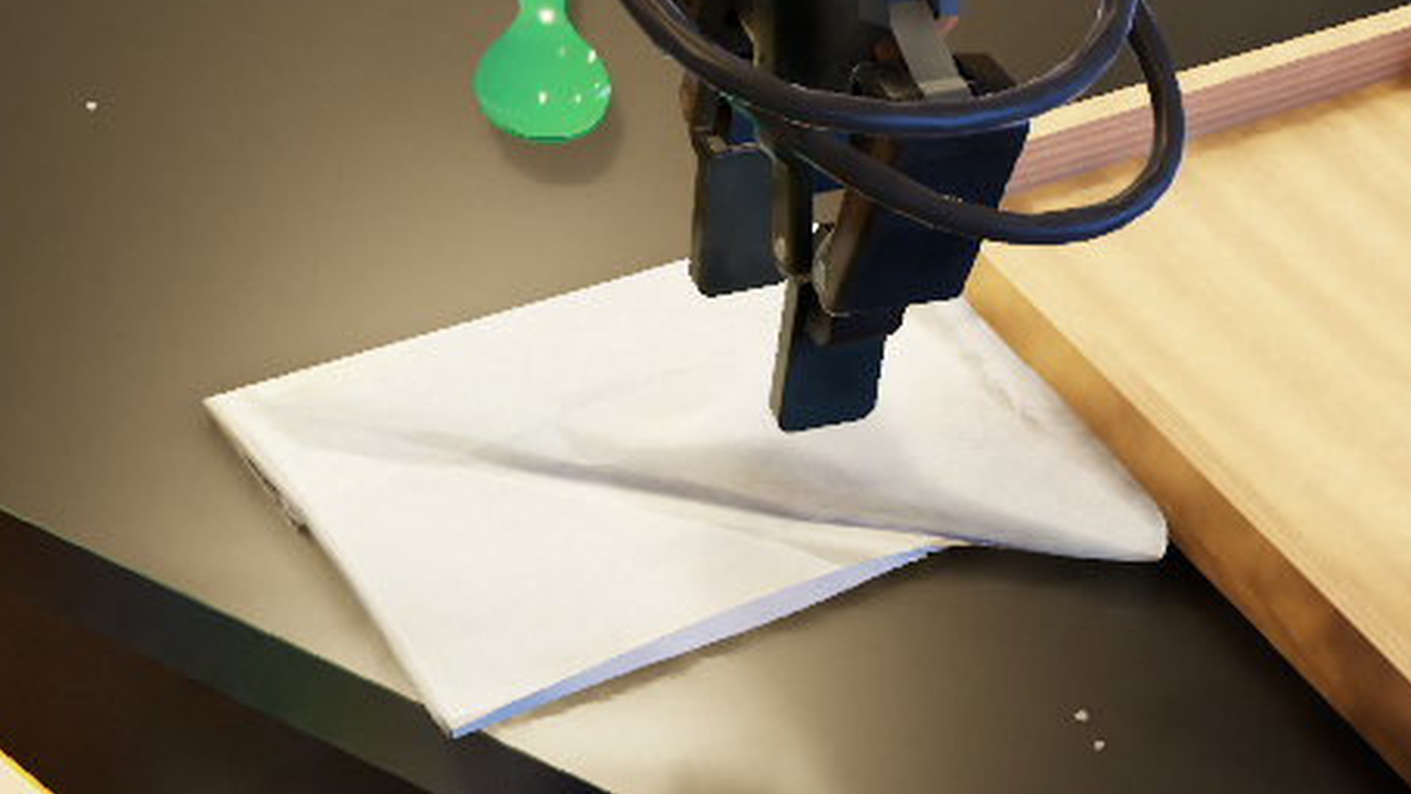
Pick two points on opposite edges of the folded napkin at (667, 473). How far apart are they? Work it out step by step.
Real size ≈ 17.5 cm
Opposite edges: (328, 560), (1041, 379)
Apparent size = √((1041 - 328)² + (560 - 379)²) = 736 px
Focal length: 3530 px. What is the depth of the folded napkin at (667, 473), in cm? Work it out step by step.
Depth = focal length × real size / apparent size = 3530 × 17.5 / 736 = 83.9 cm
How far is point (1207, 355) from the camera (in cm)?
86.0
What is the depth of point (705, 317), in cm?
84.2
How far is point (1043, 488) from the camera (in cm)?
81.1
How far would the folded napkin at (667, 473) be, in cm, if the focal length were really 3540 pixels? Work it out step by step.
Depth = focal length × real size / apparent size = 3540 × 17.5 / 736 = 84.2 cm
